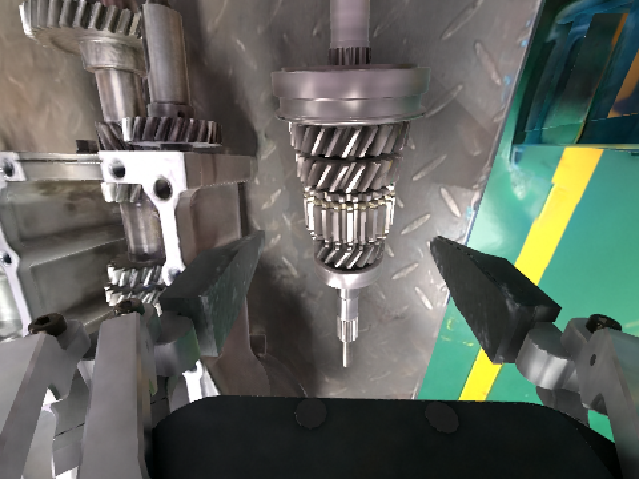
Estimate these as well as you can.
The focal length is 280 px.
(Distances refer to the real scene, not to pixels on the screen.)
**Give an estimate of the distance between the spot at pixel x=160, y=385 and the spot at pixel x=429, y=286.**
Straight line: 194 millimetres.

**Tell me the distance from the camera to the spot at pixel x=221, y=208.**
172 millimetres.

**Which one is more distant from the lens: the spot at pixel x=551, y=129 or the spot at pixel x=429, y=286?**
the spot at pixel x=551, y=129

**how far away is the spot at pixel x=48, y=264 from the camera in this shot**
187 millimetres.

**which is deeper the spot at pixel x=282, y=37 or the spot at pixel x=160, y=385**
Looks like the spot at pixel x=282, y=37.

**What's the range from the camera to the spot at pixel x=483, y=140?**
I'd estimate 165 millimetres.

